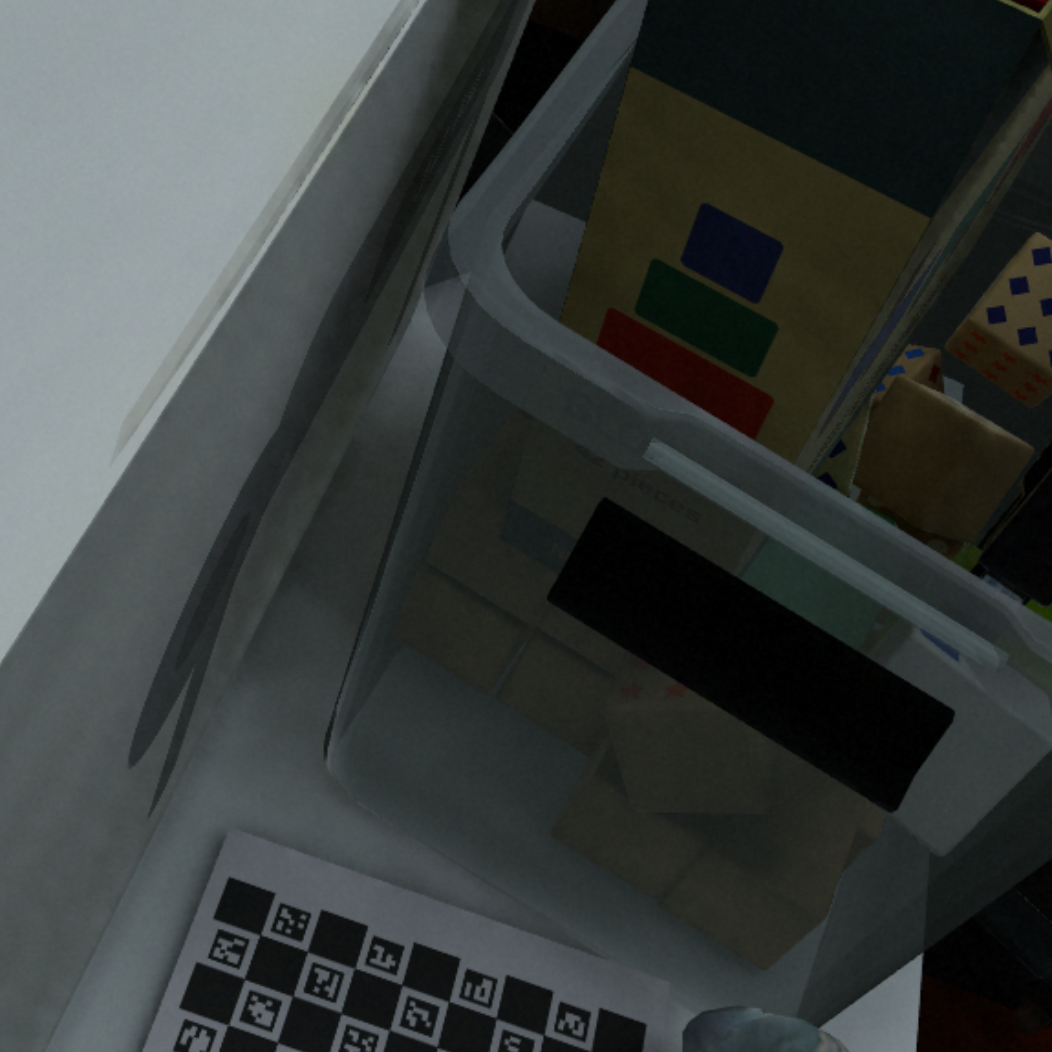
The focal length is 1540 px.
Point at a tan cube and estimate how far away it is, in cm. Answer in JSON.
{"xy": [954, 445], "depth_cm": 69.7}
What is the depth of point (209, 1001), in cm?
57.7
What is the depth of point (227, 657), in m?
0.599
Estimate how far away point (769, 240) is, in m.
0.406
